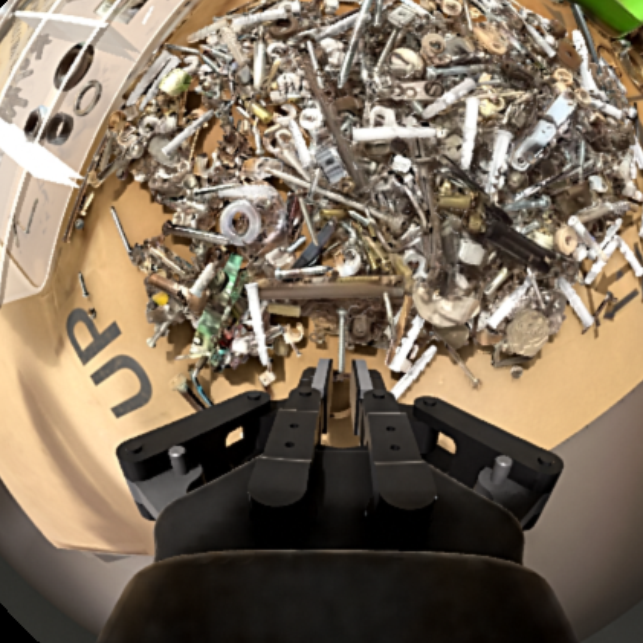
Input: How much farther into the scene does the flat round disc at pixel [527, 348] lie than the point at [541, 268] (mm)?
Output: 21 millimetres
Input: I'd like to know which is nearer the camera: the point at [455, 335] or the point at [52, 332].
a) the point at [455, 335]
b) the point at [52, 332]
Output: a
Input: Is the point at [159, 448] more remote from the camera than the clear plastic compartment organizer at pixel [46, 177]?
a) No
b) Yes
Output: a
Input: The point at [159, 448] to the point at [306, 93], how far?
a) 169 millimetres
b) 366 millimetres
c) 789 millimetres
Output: a
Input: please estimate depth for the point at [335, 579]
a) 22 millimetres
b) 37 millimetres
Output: a
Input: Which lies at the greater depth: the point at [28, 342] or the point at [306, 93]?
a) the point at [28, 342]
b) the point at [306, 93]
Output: a
